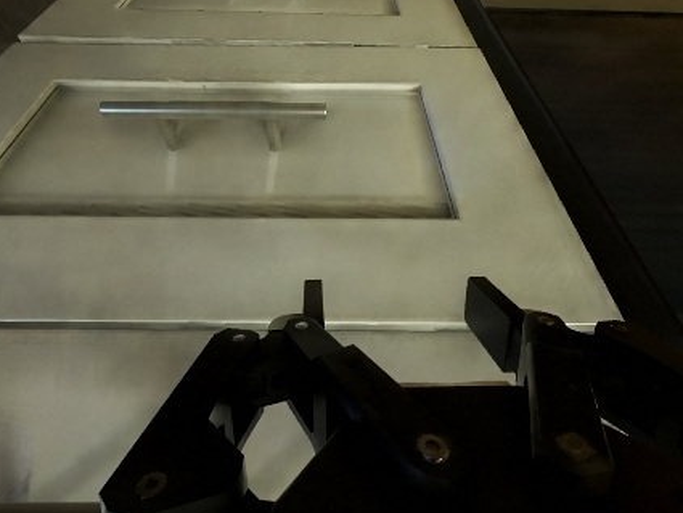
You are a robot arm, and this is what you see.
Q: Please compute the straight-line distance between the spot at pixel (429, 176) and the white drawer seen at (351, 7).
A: I'd say 11.5 inches.
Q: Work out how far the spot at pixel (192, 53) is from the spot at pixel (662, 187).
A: Around 14.9 inches, point to point.
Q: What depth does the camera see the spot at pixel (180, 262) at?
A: It's roughly 8.1 inches from the lens.
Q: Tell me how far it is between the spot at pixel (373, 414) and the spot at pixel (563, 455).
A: Estimated: 1.3 inches.
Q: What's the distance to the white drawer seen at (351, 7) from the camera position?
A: It's roughly 16.8 inches from the lens.
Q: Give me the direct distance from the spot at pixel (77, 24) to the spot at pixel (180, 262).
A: About 13.0 inches.
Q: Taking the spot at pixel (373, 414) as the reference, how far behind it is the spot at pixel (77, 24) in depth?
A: Estimated 10.7 inches.
